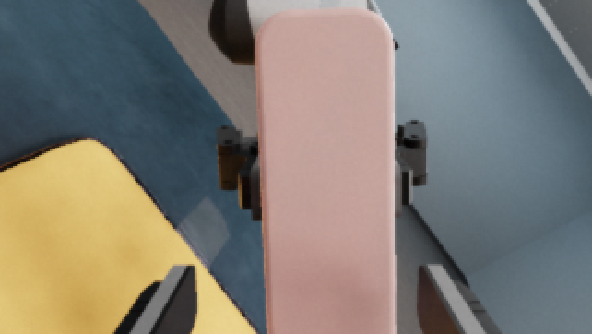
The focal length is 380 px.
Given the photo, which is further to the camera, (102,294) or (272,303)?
(102,294)

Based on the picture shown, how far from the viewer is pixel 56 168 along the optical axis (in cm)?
30.7

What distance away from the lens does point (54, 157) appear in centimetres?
31.0

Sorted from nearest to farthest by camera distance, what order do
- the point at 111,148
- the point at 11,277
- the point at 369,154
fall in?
the point at 369,154, the point at 11,277, the point at 111,148

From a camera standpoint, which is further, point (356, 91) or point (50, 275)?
point (50, 275)

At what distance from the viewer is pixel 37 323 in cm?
25.0

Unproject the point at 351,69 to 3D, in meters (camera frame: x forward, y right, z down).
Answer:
(0.130, 0.021, -0.036)

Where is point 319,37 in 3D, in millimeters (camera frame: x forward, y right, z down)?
(127, 9, -47)

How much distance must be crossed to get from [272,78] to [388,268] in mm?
84

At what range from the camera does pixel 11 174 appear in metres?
0.28

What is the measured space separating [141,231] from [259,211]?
0.754 feet

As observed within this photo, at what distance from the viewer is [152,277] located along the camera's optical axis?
13.20 inches

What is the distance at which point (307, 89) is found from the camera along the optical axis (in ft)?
0.43

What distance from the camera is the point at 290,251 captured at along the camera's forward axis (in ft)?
0.49

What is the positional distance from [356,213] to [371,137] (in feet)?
0.10

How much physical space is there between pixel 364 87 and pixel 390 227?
0.05 meters

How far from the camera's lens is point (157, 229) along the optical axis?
0.36 meters
